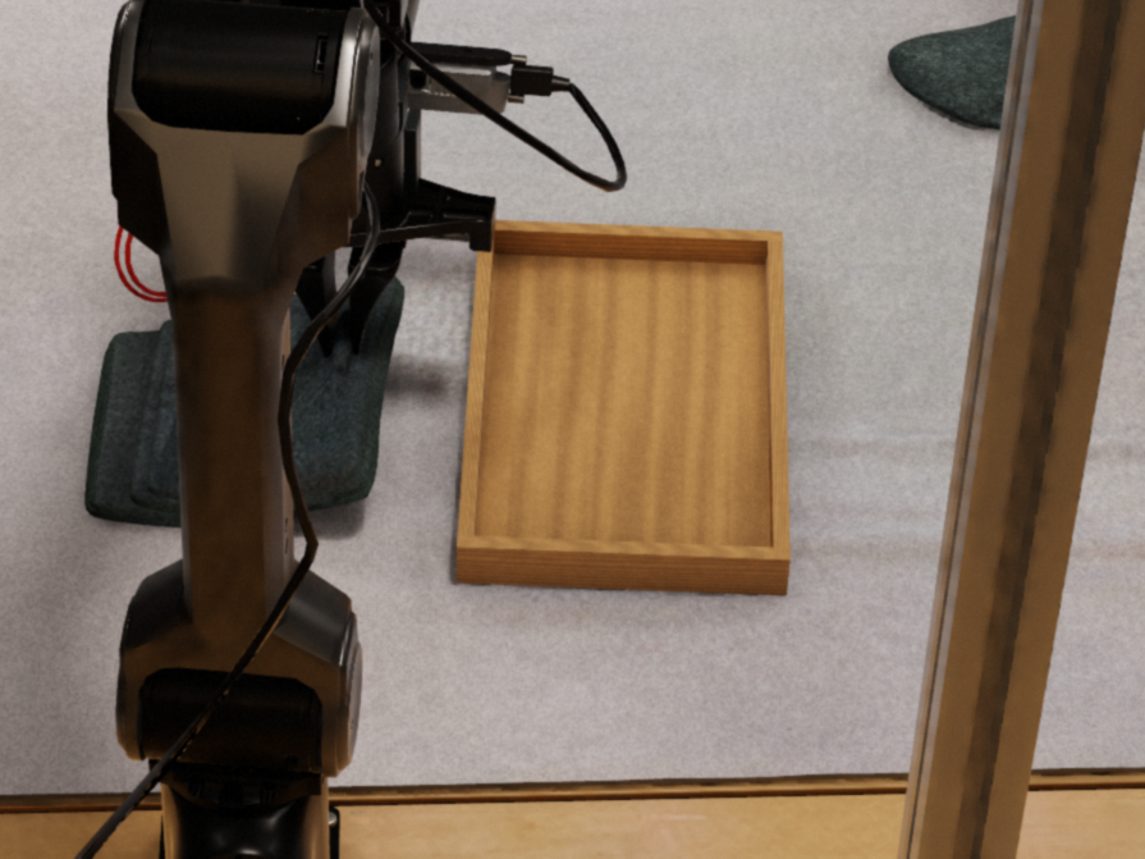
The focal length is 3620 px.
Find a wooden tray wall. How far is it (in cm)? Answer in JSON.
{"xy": [691, 578], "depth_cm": 174.6}
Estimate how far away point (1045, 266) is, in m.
1.225
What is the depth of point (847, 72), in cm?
205.6
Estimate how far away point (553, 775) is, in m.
1.668
